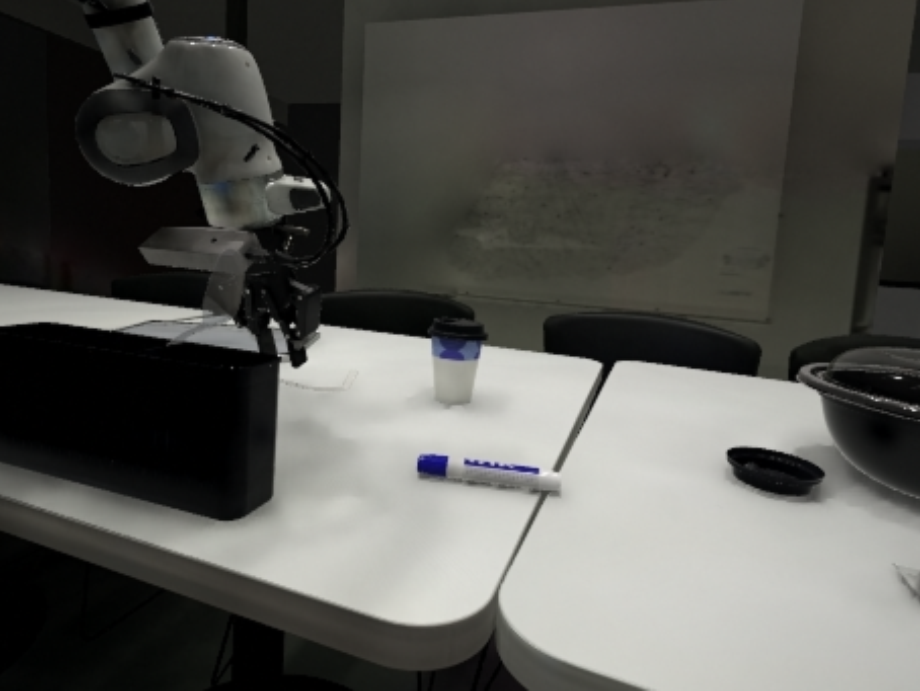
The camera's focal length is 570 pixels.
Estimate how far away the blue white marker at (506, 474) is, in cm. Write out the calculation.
Physical size ~ 9.7 cm
Edges: (448, 467), (561, 481)
Size in the image = sqrt((561 - 448)**2 + (481 - 467)**2) = 114 px
Depth = focal length * physical size / size in the image = 570 * 9.7 / 114 = 48.5 cm
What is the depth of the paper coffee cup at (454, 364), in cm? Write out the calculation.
Physical size ~ 8.6 cm
Edges: (451, 404), (457, 340)
Size in the image = sqrt((457 - 451)**2 + (404 - 340)**2) = 64 px
Depth = focal length * physical size / size in the image = 570 * 8.6 / 64 = 76.6 cm
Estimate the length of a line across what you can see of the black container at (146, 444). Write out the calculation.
Physical size ~ 13.0 cm
Edges: (117, 492), (139, 334)
Size in the image = sqrt((139 - 117)**2 + (492 - 334)**2) = 160 px
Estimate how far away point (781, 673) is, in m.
0.296
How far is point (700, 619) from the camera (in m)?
0.337
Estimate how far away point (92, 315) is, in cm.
127.8
